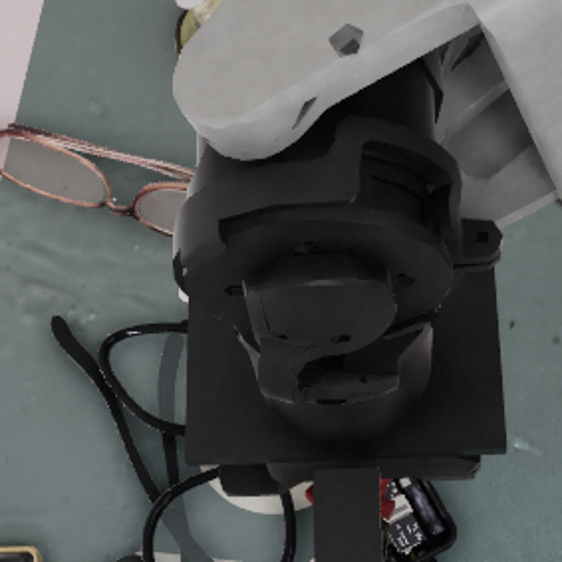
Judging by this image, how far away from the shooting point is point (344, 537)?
1.230ft

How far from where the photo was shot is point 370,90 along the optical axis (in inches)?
11.30

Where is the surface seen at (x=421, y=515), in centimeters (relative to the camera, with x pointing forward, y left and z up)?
(54.3, -6.0, -10.1)

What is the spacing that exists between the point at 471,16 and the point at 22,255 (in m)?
0.402

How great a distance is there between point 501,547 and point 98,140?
281 millimetres

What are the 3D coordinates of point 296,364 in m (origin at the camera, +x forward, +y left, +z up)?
(0.312, -0.004, -0.020)

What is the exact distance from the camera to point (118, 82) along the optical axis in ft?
2.174

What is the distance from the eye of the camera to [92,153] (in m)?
0.645

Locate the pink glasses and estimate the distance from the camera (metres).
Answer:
[72, 173], 0.618 metres

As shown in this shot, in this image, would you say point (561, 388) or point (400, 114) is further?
point (561, 388)

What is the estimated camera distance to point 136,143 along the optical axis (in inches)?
25.42

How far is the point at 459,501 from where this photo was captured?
55.0cm

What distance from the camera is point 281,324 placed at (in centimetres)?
29.8

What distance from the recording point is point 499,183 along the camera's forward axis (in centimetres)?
32.9

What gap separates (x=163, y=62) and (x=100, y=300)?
0.135 meters

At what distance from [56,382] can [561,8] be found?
0.386 meters
